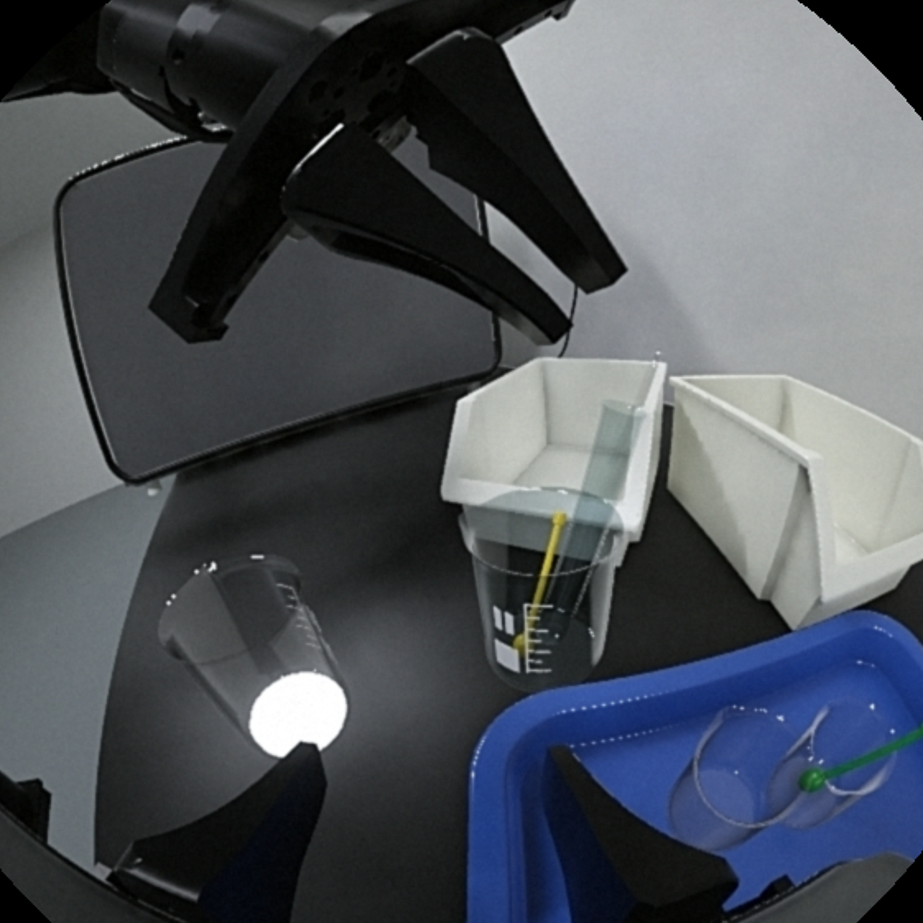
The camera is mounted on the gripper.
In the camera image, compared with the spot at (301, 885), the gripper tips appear higher.
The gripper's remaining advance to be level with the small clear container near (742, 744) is 1.4 cm.
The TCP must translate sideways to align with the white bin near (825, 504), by 21.6 cm right.
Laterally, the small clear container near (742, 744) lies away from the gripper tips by 13.5 cm right.
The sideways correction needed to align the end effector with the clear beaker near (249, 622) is 11.4 cm left.
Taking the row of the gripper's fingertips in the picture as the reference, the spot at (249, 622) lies above it.
